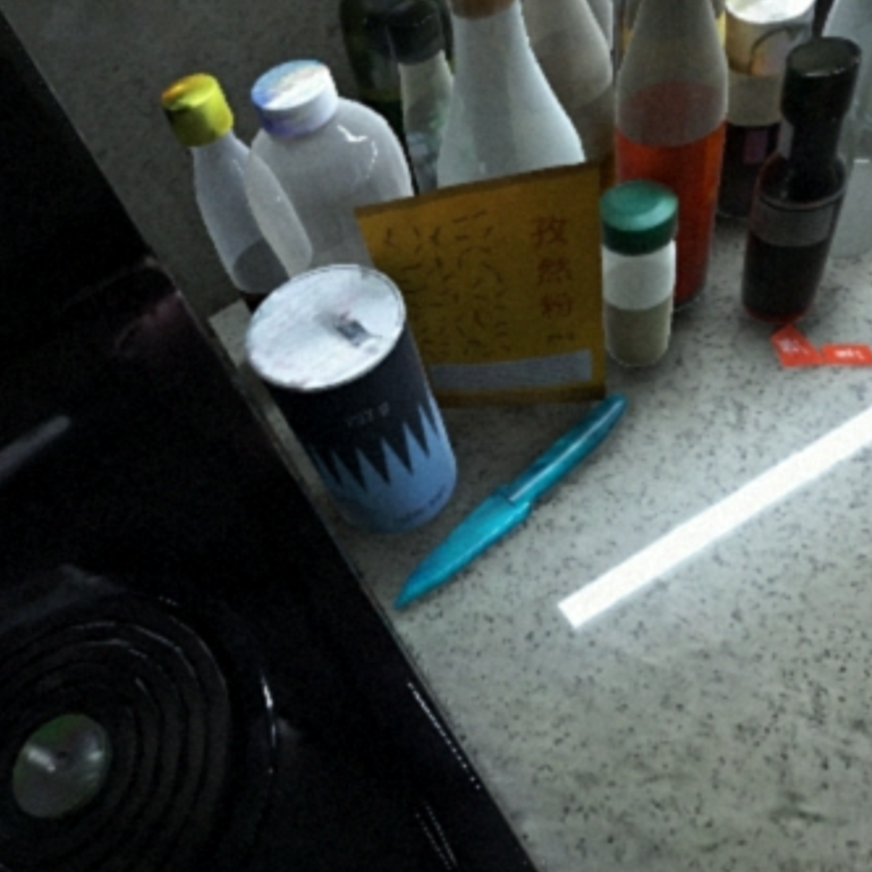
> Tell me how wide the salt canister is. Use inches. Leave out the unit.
3.0
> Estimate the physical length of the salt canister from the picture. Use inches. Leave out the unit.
6.2
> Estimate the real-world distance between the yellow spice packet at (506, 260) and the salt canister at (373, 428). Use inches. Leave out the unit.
4.4
